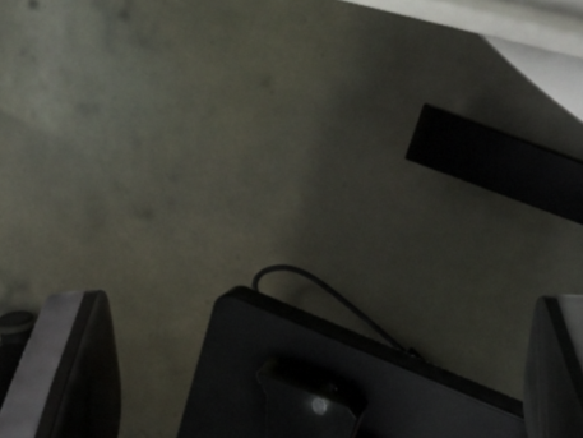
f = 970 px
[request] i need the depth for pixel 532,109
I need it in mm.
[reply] 1221
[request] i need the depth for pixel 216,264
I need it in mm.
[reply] 1437
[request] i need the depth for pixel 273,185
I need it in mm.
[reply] 1369
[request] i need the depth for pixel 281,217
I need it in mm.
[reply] 1380
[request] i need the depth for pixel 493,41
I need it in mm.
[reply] 509
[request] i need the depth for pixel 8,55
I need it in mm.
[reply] 1442
